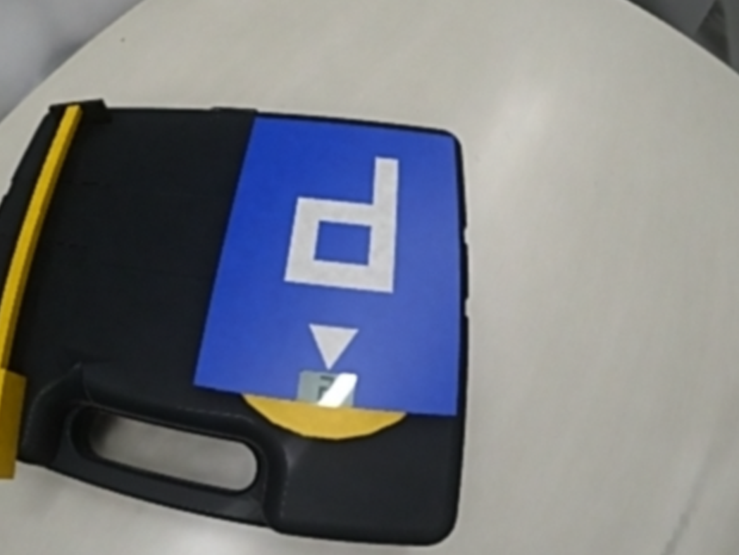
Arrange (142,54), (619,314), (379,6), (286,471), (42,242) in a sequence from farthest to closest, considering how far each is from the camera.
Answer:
1. (379,6)
2. (142,54)
3. (619,314)
4. (42,242)
5. (286,471)

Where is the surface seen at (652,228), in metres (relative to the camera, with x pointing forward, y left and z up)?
(0.301, -0.221, 0.033)

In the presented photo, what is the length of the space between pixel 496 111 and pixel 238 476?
309 millimetres

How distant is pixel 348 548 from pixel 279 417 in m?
0.10

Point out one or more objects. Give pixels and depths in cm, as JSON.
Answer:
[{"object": "blue parking panel", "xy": [379, 286], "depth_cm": 19.2}]

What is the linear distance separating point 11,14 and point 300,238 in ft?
1.08

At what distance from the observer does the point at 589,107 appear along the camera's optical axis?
344mm

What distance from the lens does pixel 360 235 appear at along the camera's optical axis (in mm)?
200

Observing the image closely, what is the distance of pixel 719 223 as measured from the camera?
314mm

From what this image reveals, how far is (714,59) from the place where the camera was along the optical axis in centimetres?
42.4

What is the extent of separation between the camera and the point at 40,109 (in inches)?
11.45

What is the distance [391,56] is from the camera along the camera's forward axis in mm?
341

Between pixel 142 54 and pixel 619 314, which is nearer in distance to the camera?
pixel 619 314

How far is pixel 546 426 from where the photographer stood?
0.786 feet

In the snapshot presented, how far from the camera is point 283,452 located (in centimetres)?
16.7

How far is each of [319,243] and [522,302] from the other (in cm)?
14.0

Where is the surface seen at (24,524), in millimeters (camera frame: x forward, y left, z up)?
(180, 192, -153)

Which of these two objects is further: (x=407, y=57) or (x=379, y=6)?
(x=379, y=6)
